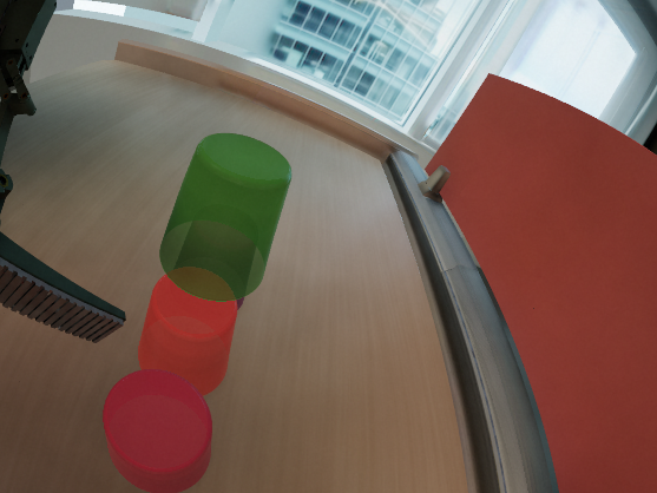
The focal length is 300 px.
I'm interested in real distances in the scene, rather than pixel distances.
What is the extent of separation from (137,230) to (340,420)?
0.925 feet

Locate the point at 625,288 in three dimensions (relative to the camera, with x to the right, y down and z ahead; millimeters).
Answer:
(323, 44, 212)

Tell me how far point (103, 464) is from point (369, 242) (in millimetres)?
450

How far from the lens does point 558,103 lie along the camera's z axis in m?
0.358

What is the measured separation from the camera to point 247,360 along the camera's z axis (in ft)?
0.801

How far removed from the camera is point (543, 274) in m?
0.334

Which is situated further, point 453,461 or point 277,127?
point 277,127

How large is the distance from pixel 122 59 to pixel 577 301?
46.81 inches

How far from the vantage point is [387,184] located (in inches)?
29.05

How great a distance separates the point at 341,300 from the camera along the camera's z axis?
1.174ft

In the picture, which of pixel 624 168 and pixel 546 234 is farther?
pixel 546 234

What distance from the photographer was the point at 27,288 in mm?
67

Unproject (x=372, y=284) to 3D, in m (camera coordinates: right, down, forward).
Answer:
(0.060, 0.052, 0.408)

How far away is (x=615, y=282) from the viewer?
227mm

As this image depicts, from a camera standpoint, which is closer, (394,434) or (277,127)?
(394,434)

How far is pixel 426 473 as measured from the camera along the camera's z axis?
0.229 metres

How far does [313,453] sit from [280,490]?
43 mm

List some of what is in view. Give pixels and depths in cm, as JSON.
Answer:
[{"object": "green plastic cup", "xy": [229, 243], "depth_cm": 15.4}, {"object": "orange plastic cup", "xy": [194, 333], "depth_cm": 15.5}, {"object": "red plastic cup", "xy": [163, 418], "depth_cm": 11.2}]
